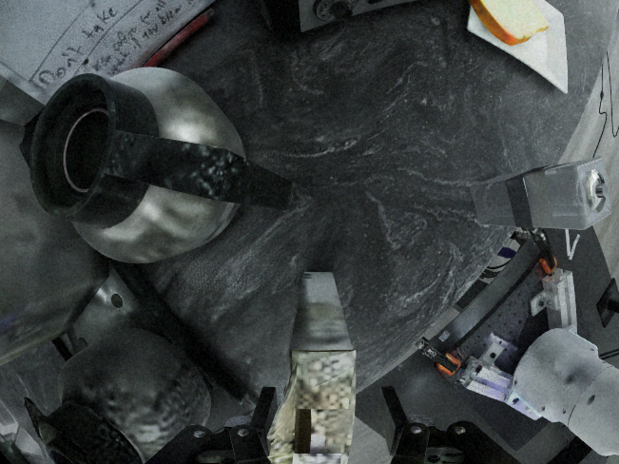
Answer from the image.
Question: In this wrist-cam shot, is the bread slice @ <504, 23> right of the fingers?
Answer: Yes.

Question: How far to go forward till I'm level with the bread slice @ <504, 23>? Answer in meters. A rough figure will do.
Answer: 0.10 m.

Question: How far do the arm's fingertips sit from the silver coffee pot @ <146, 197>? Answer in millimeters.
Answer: 162 mm.

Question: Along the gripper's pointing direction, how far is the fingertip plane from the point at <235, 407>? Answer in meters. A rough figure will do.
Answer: 0.13 m.

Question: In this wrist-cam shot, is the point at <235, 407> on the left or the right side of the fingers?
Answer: Left.

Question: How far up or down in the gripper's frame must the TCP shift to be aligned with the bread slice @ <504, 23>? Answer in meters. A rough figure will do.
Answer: Up by 0.35 m.

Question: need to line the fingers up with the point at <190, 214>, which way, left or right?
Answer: Left.

